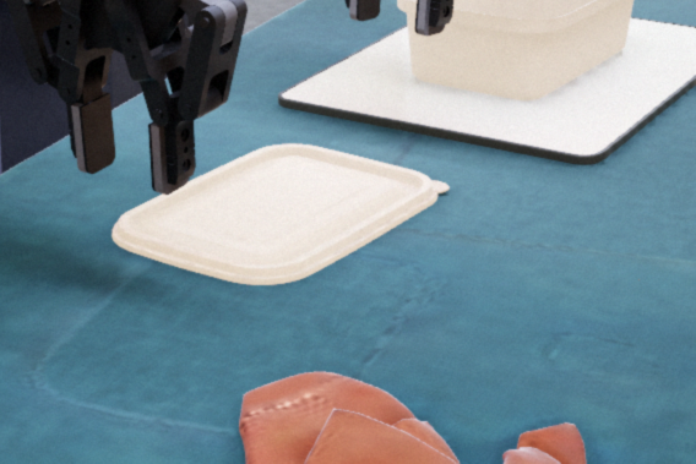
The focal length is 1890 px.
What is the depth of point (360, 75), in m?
1.27
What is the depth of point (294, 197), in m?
1.06
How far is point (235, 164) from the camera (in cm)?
110.9
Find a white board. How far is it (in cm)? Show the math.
Position in the image: (592, 135)
Edge pixels: (278, 102), (690, 88)
Apparent size = sqrt((690 - 278)^2 + (102 - 88)^2) = 412 px
Real size: about 27.1 cm
Distance from the camera = focal length * real size / apparent size = 1890 * 27.1 / 412 = 124.3 cm
